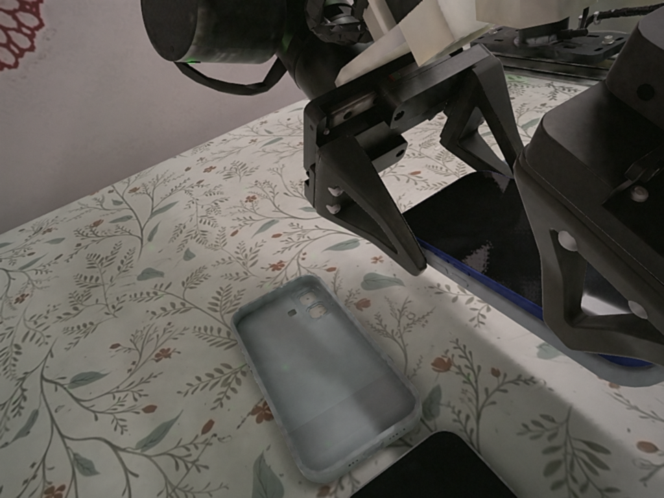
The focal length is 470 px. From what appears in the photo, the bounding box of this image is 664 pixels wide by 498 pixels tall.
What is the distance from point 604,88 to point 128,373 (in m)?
0.342

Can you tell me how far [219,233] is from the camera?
0.469m

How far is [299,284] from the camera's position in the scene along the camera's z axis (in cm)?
36.4

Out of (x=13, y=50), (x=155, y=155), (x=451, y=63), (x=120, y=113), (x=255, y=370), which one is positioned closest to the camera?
(x=451, y=63)

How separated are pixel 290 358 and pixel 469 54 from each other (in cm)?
21.5

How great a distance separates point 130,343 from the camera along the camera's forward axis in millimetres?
369

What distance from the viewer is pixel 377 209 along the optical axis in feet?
0.779

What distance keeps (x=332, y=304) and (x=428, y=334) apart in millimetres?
76

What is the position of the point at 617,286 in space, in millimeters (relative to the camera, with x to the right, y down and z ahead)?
(65, 9, 106)

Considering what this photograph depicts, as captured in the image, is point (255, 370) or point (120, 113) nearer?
point (255, 370)

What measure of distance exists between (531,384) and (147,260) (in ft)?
1.193

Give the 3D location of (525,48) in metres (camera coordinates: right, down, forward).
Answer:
(0.245, -0.253, 0.590)

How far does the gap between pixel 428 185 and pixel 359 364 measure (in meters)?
0.213

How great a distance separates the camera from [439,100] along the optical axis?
27.1cm

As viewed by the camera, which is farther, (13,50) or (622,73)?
(13,50)

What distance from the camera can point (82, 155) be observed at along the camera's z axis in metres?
0.681

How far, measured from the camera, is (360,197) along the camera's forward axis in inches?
9.36

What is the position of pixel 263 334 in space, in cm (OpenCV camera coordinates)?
(-4.9, 6.1, 33.3)

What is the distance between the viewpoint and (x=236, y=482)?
0.828 ft

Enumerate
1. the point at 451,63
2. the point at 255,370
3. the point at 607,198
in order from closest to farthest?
the point at 607,198
the point at 451,63
the point at 255,370

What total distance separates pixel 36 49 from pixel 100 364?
477 millimetres

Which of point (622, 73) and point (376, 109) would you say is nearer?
point (622, 73)

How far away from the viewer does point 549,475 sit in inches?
8.49
